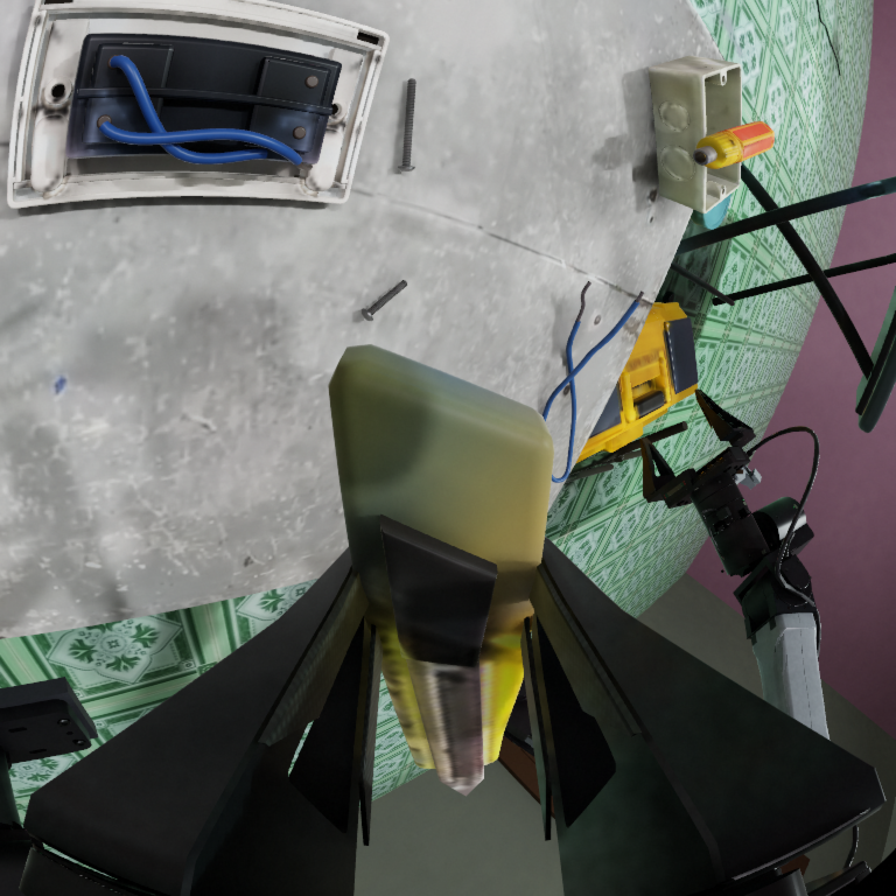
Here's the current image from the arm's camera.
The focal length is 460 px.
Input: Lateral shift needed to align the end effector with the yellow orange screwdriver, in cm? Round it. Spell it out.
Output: Right eighteen centimetres.
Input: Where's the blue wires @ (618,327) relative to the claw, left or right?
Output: Right.
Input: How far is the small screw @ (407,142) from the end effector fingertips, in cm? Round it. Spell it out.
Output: Fifteen centimetres.
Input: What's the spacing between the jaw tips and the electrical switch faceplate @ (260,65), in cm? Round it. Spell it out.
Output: Fourteen centimetres.
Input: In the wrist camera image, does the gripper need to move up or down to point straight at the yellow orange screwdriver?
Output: Up.
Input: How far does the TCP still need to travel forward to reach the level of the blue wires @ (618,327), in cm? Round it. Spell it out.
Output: Twenty centimetres.
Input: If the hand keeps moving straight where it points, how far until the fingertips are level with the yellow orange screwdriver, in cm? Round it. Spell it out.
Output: Eighteen centimetres.
